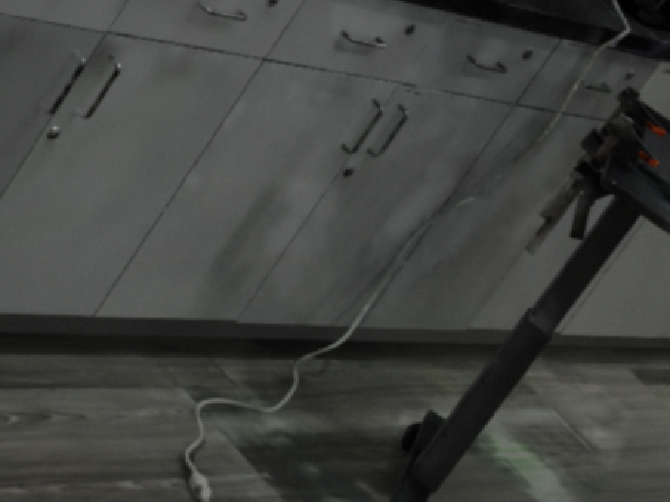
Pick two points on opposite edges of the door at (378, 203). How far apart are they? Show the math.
Physical size: about 55.1 cm
Edge pixels: (294, 324), (457, 93)
Apparent size = sqrt((457 - 294)^2 + (324 - 93)^2) = 283 px
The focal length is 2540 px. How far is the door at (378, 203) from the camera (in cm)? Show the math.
Depth = focal length * physical size / apparent size = 2540 * 55.1 / 283 = 494.5 cm
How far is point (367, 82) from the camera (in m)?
4.433
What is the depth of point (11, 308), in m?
4.152
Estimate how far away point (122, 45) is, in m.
3.885
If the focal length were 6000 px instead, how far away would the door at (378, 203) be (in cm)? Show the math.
Depth = focal length * physical size / apparent size = 6000 * 55.1 / 283 = 1168.2 cm
